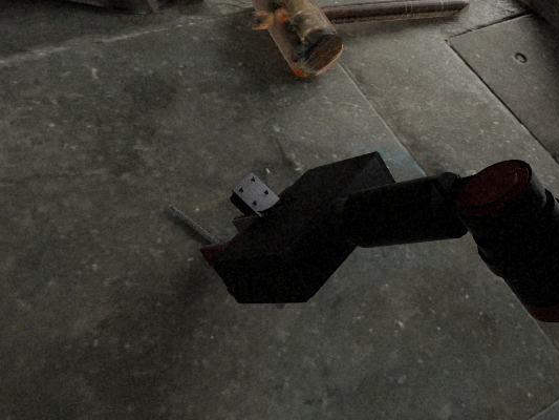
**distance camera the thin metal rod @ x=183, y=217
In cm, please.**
65.9

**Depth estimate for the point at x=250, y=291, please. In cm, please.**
52.2

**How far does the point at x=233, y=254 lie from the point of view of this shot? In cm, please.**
52.0

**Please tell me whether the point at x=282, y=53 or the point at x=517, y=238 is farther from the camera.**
point at x=282, y=53

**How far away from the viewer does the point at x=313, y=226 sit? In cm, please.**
49.2

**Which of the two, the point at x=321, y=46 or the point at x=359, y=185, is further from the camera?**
point at x=321, y=46

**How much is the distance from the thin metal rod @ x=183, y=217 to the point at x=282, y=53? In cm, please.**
26.4

